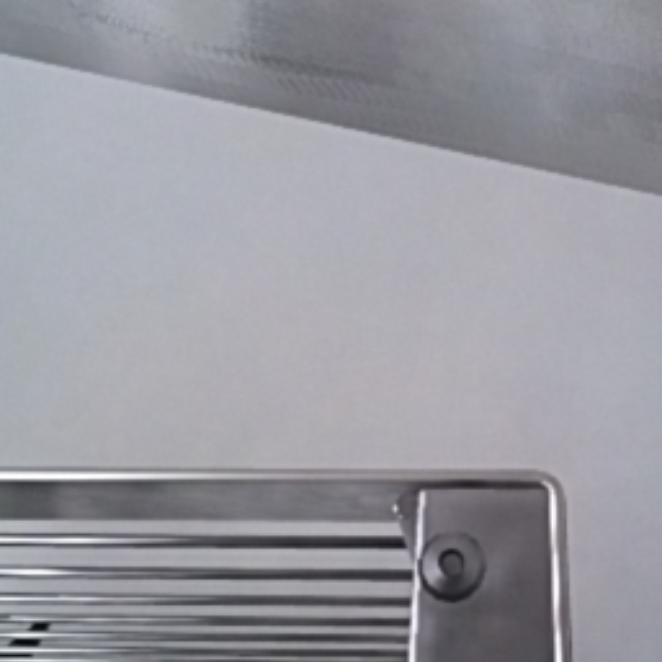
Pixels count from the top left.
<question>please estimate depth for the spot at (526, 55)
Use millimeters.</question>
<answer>456 millimeters.</answer>
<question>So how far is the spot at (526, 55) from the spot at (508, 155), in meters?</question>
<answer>0.099 meters.</answer>
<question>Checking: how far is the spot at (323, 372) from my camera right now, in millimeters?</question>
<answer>366 millimeters.</answer>
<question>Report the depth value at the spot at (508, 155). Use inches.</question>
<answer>21.4 inches.</answer>
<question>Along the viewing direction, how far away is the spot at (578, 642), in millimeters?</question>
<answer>302 millimeters.</answer>
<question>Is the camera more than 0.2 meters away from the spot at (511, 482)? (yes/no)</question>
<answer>No.</answer>
